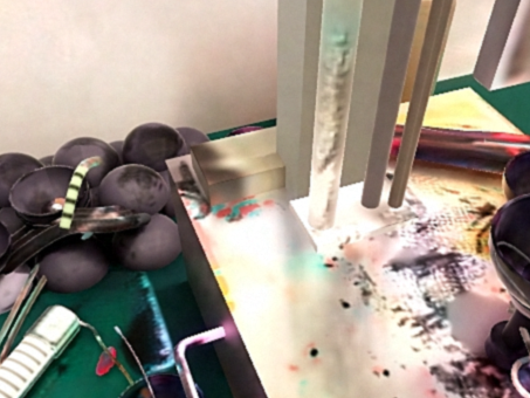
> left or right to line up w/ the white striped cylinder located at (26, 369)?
left
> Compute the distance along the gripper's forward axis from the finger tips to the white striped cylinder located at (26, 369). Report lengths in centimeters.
Something like 24.3 cm.
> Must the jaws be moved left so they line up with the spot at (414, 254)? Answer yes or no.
no
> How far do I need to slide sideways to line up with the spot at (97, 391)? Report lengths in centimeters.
Approximately 16.5 cm left.
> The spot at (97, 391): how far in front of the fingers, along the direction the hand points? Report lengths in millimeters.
245 mm along the approach axis.
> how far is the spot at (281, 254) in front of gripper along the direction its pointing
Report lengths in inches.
8.9 in along the approach axis.
